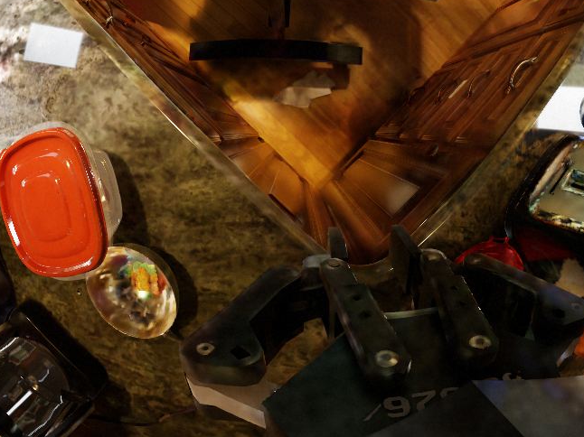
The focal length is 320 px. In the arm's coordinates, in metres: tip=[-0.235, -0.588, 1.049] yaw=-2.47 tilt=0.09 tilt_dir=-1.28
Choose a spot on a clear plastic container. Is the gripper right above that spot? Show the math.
Clear plastic container: at (102, 163)
Spot straight below the gripper: (303, 145)
Error right in the image ~ -0.251 m
Error up in the image ~ 0.037 m (measured parallel to the ground, though from here the point appears below the landing spot)
Image right, in the arm's axes = (cos(yaw), sin(yaw)) = (cos(-2.47), sin(-2.47)) = (-0.783, -0.622)
Image up, in the arm's axes = (-sin(yaw), cos(yaw)) = (0.622, -0.783)
Move = error right * image right + error up * image up = -0.251 * (-0.783, -0.622) + 0.037 * (0.622, -0.783) = (0.220, 0.127) m
Goal = tip + move = (-0.235, -0.588) + (0.220, 0.127) = (-0.015, -0.461) m
Distance to move = sqrt(0.220**2 + 0.127**2) = 0.254 m
Lined up (within 0.02 m)? 0.254 >= 0.02, so no
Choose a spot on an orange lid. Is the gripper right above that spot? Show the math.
Orange lid: at (59, 201)
Spot straight below the gripper: (303, 145)
Error right in the image ~ -0.276 m
Error up in the image ~ 0.006 m (measured parallel to the ground, though from here the point appears below the landing spot)
Image right, in the arm's axes = (cos(yaw), sin(yaw)) = (cos(-2.47), sin(-2.47)) = (-0.783, -0.622)
Image up, in the arm's axes = (-sin(yaw), cos(yaw)) = (0.622, -0.783)
Move = error right * image right + error up * image up = -0.276 * (-0.783, -0.622) + 0.006 * (0.622, -0.783) = (0.220, 0.167) m
Goal = tip + move = (-0.235, -0.588) + (0.220, 0.167) = (-0.015, -0.421) m
Distance to move = sqrt(0.220**2 + 0.167**2) = 0.276 m
Lined up (within 0.02 m)? 0.276 >= 0.02, so no
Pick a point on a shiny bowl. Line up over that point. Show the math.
Shiny bowl: at (157, 309)
Spot straight below the gripper: (303, 145)
Error right in the image ~ -0.218 m
Error up in the image ~ -0.152 m
Image right, in the arm's axes = (cos(yaw), sin(yaw)) = (cos(-2.47), sin(-2.47)) = (-0.783, -0.622)
Image up, in the arm's axes = (-sin(yaw), cos(yaw)) = (0.622, -0.783)
Move = error right * image right + error up * image up = -0.218 * (-0.783, -0.622) + (-0.152) * (0.622, -0.783) = (0.076, 0.255) m
Goal = tip + move = (-0.235, -0.588) + (0.076, 0.255) = (-0.159, -0.333) m
Distance to move = sqrt(0.076**2 + 0.255**2) = 0.266 m
Lined up already (within 0.02 m)? 0.266 >= 0.02, so no
